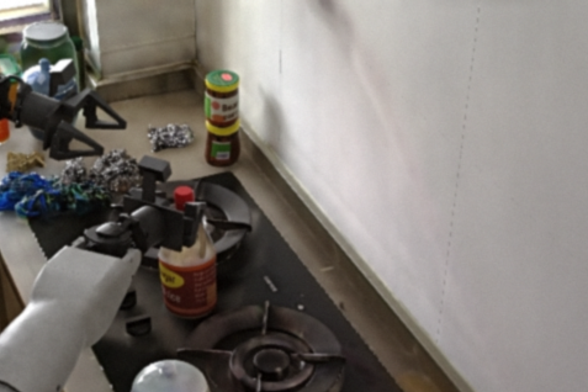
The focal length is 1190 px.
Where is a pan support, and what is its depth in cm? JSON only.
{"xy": [247, 319], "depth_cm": 190.9}
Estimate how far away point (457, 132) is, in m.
1.64
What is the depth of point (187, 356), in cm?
183.0
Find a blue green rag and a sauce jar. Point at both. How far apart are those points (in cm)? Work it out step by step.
Blue green rag: pixel (28, 201), depth: about 217.5 cm
Sauce jar: pixel (224, 123), depth: about 228.4 cm
Offset across the image: about 38.5 cm
Depth offset = 228.4 - 217.5 = 10.9 cm
Straight-line distance = sqrt(offset across the image^2 + depth offset^2) = sqrt(38.5^2 + 10.9^2) = 40.0 cm
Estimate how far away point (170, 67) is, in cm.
257.3
